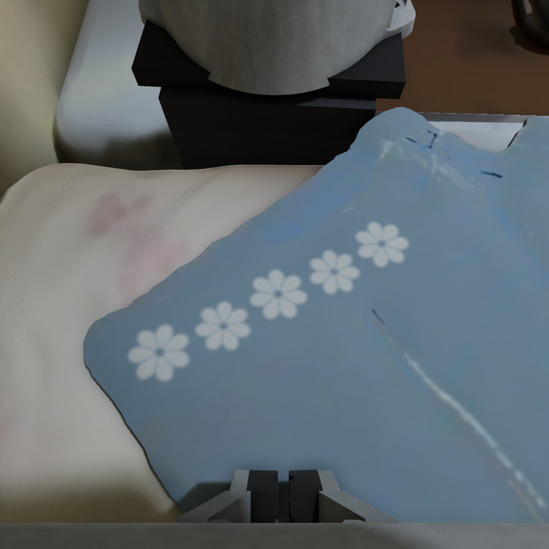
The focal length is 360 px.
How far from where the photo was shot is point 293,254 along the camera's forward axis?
0.174 m

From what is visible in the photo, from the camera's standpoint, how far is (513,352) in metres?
0.155

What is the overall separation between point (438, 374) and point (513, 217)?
9.4 centimetres

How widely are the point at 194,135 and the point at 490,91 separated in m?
0.515

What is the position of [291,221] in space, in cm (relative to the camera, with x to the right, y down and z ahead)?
(0.9, -2.8, 18.4)

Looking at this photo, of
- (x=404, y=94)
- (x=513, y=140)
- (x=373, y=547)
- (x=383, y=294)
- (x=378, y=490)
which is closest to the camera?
(x=373, y=547)

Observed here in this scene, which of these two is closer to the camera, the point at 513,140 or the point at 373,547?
the point at 373,547

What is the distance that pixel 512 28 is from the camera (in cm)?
59.8

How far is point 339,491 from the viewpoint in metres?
0.104

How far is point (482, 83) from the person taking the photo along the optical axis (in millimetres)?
550

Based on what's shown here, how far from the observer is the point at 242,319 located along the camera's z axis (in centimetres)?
16.1

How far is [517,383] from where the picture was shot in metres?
0.150

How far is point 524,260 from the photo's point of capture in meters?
0.172

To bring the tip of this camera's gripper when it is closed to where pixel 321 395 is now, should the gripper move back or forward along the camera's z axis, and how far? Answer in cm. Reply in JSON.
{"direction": "forward", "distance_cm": 2.6}

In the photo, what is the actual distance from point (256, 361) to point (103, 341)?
0.233 feet

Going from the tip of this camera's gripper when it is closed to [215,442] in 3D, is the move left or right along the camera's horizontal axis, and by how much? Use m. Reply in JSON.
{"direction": "left", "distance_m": 0.027}

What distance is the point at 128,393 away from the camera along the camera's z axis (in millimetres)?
154

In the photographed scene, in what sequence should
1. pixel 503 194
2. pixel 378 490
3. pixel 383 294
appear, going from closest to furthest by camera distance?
pixel 378 490
pixel 383 294
pixel 503 194

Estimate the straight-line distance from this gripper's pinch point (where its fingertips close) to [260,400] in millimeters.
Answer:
35

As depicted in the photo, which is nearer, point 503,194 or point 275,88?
point 503,194

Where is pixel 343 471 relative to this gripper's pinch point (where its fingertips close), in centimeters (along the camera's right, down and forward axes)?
(2.4, 0.2, 1.6)

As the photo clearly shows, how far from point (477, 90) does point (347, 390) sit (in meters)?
0.588

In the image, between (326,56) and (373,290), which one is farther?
(326,56)

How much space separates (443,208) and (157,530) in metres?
0.178

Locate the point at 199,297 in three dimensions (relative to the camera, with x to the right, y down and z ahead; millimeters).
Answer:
(-35, 11, 167)

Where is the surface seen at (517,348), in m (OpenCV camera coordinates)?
(0.106, 0.032, 0.155)
